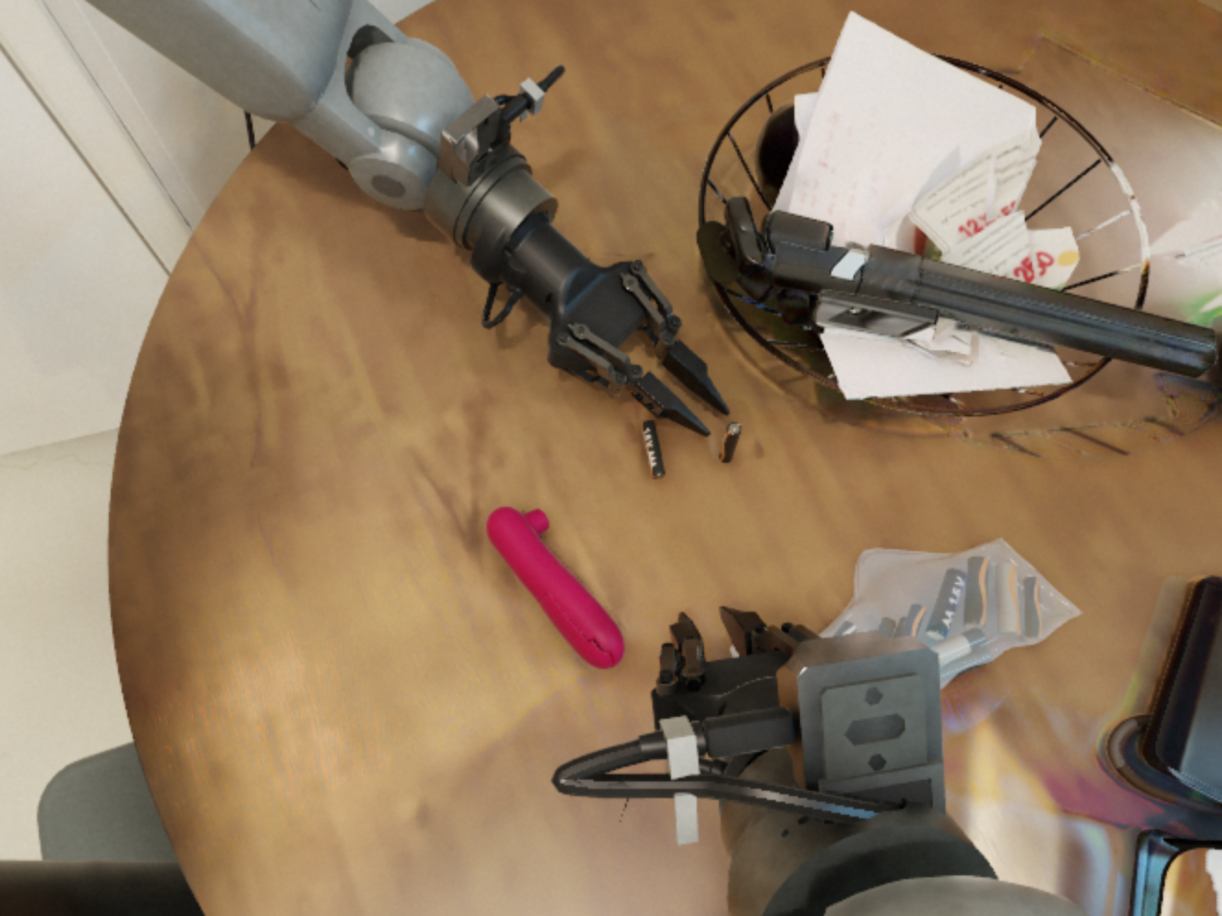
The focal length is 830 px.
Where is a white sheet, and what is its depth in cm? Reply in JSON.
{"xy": [869, 168], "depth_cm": 53.3}
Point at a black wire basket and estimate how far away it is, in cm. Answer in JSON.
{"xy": [940, 410], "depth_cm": 51.1}
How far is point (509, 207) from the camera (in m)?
0.538
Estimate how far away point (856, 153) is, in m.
0.536
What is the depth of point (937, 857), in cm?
22.6
